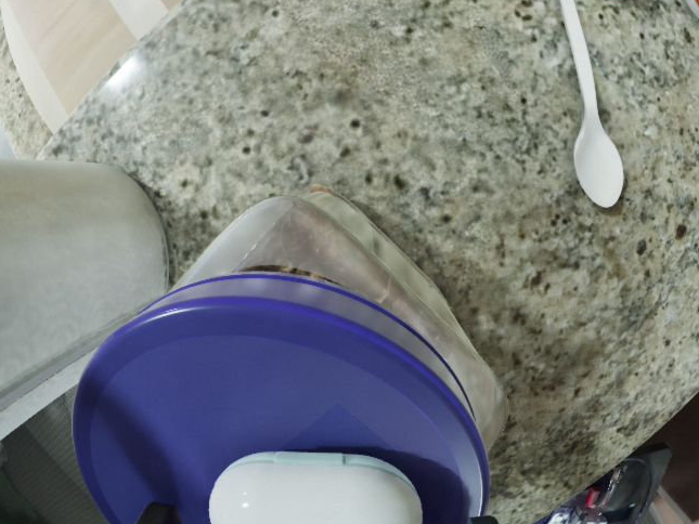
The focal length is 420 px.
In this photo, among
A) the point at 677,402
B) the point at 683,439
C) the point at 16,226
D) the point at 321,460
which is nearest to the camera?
the point at 321,460

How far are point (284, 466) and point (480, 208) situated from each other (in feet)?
0.680

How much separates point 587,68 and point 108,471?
1.005 feet

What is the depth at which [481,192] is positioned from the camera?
9.55 inches

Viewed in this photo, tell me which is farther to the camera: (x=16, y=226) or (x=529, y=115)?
(x=529, y=115)

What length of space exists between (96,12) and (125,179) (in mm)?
228

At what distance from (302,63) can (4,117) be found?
1.294 feet

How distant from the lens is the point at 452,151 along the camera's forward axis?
0.782 feet

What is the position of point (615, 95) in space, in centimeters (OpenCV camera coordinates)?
(17.8, -11.1, 22.5)

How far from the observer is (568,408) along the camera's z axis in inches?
10.60

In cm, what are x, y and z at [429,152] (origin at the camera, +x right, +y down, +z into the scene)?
(4.8, -6.5, 23.9)

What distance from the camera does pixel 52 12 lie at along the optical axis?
305 millimetres

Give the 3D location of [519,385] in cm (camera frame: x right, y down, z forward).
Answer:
(11.8, 8.8, 26.6)

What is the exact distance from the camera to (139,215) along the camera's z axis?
228 millimetres

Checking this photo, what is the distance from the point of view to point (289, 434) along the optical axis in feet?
0.279

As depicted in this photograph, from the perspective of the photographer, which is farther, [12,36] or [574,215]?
[12,36]

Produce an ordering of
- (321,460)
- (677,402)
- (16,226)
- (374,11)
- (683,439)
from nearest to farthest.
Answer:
(321,460) < (16,226) < (374,11) < (677,402) < (683,439)

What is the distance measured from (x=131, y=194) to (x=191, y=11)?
0.126 meters

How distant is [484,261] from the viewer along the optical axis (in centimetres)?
25.1

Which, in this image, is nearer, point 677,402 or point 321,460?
point 321,460

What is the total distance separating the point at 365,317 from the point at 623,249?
244mm

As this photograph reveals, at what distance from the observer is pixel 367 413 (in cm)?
8.3

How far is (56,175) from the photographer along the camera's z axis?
174 mm
